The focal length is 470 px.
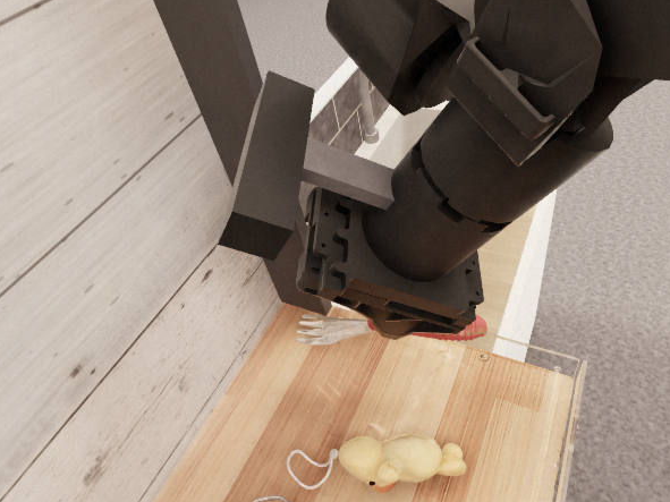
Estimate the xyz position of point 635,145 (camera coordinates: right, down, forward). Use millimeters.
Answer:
(886, -313, 1413)

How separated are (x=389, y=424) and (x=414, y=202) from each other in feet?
0.698

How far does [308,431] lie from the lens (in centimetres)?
36.7

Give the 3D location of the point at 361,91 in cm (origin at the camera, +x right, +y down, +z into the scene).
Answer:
(3.1, -19.4, 56.8)

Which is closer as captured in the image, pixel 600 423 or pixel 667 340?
pixel 600 423

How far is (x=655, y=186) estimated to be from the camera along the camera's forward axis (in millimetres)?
1287

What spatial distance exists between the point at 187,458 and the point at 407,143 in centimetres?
50.5

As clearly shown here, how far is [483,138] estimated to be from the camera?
17.4cm

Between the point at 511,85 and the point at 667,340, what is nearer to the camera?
the point at 511,85

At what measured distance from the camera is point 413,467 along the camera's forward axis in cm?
31.0

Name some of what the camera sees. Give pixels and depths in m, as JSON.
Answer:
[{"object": "yellow plush duck", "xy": [417, 451], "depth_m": 0.313}, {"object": "fork", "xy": [332, 330], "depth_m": 0.359}]

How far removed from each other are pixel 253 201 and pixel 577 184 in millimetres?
1375

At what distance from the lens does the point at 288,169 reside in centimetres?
20.1

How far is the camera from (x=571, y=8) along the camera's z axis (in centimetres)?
10.5

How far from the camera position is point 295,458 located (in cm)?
35.5

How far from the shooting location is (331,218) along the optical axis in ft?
0.814

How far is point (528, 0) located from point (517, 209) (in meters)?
0.096

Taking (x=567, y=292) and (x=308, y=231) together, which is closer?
(x=308, y=231)
